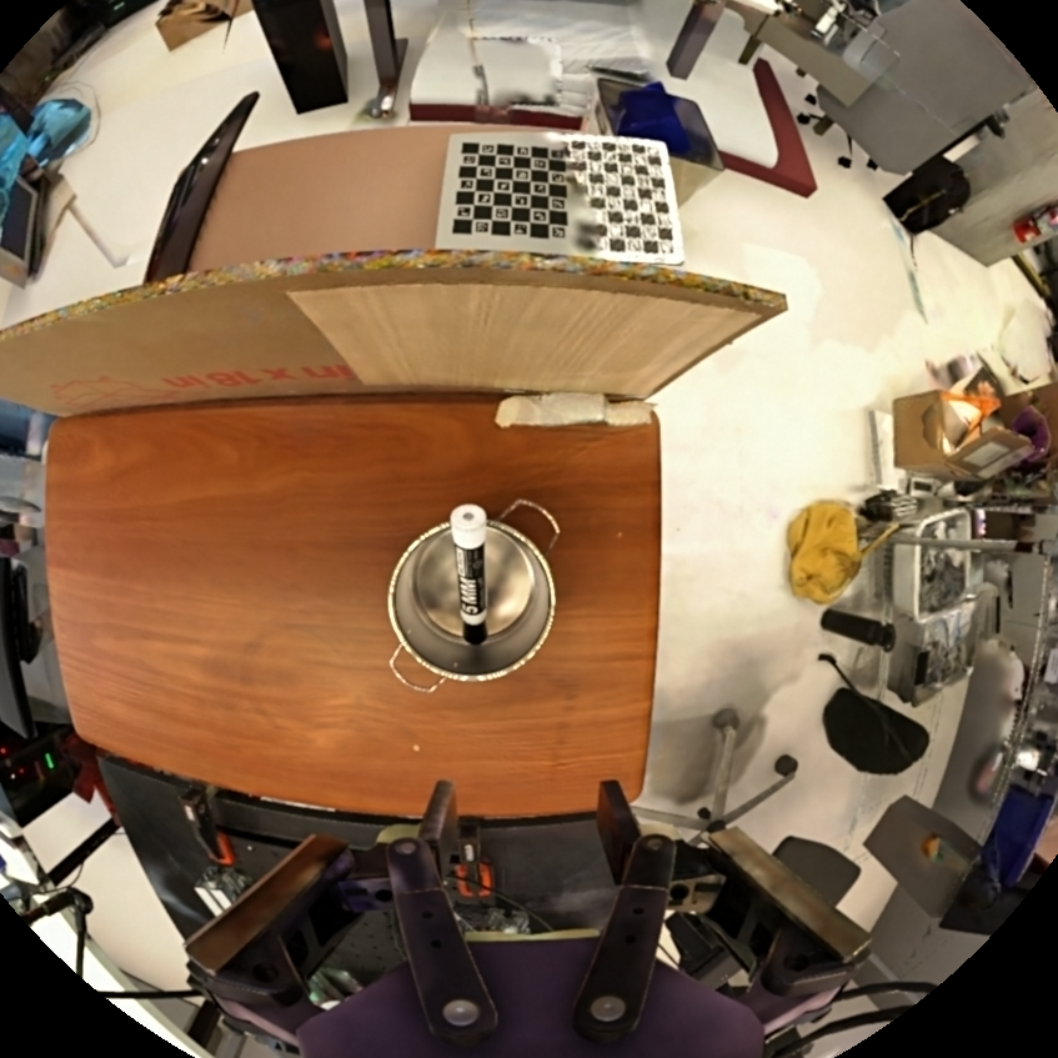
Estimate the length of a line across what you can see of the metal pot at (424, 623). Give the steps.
Physical size ≈ 9.6 cm
Edges: (388, 595), (555, 595)
Size in the image = 555 − 388 = 167 px
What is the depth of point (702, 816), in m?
1.040
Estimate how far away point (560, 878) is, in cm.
32.9
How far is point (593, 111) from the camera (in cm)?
99.5
